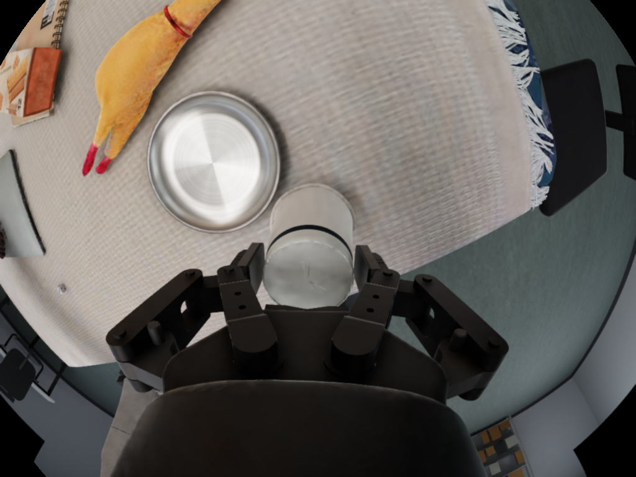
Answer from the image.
distance from the white cup at [305, 225] to the metal dish at [217, 158] is roughly 138 mm
The camera is separated from the metal dish at [217, 158] by 217 mm.
Pixel [376, 166] lies at roughly 226 mm from the camera.
